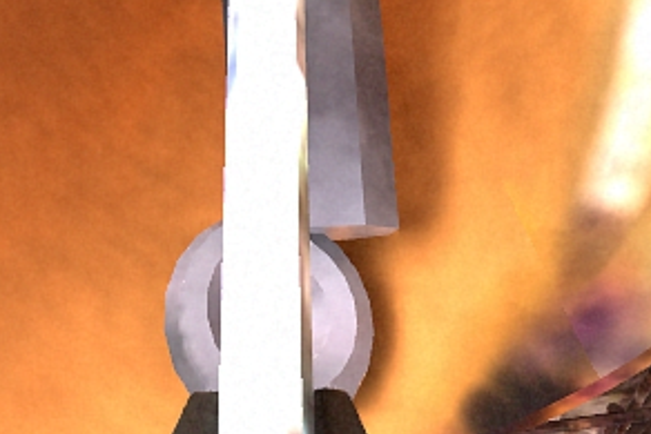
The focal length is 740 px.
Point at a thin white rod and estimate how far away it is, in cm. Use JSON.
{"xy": [273, 401], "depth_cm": 7.7}
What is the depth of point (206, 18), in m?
0.280
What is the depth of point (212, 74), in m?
0.258
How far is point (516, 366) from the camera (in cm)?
16.7
